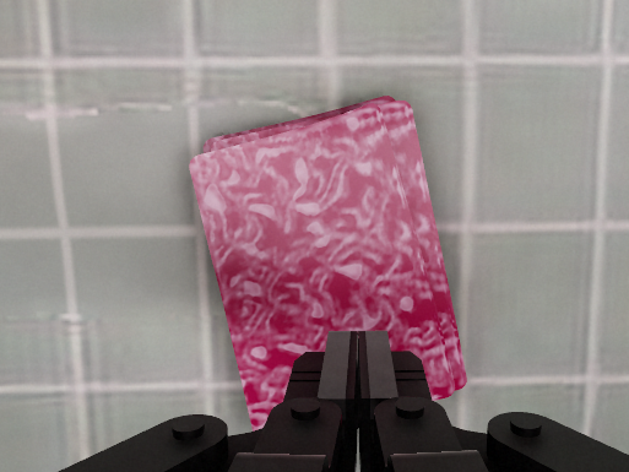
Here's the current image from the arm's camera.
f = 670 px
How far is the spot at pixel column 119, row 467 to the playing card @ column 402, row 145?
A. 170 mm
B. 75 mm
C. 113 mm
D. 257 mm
C

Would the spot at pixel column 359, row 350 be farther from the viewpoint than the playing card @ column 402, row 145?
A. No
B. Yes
A

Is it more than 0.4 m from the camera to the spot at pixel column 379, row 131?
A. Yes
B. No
B

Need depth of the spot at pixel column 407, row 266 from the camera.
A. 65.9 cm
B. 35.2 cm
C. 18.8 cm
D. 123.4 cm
C

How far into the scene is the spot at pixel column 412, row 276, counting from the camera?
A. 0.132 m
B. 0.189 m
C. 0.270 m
B

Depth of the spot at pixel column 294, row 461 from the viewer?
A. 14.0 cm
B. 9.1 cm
B

